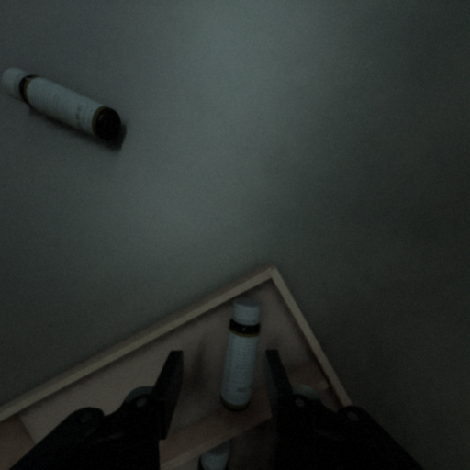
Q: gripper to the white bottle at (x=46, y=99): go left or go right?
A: Left.
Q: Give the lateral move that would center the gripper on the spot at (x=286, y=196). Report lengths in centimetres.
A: Right: 4.8 centimetres.
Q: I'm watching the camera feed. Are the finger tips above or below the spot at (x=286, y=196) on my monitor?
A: Below.
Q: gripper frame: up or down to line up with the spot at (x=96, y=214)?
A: Up.
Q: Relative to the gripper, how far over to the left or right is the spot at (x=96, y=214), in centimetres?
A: Left: 10.8 centimetres.
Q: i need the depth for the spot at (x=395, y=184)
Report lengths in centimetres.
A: Roughly 17.7 centimetres.
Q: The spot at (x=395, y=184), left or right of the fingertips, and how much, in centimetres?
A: Right: 13.6 centimetres.
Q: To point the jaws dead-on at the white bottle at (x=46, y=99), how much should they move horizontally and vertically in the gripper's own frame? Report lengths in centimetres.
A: Left: 12.7 centimetres, then up: 17.5 centimetres.
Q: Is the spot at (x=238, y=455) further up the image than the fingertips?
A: No.
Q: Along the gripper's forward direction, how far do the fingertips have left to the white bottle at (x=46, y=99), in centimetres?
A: Roughly 2.5 centimetres.
